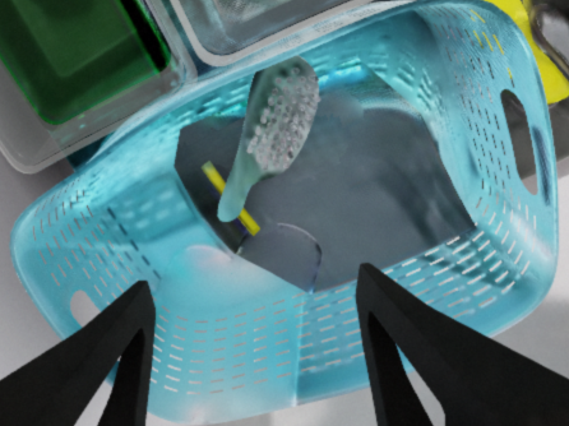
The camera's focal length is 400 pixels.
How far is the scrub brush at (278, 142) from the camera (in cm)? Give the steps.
Physical size ≈ 3.4 cm
Endpoints: (242, 133), (301, 149)
Size in the image = √((301 − 242)² + (149 − 133)²) = 61 px
Depth = focal length × physical size / size in the image = 400 × 3.4 / 61 = 22.3 cm
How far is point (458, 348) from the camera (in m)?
0.062
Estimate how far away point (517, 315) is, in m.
0.193
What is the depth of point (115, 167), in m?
0.243
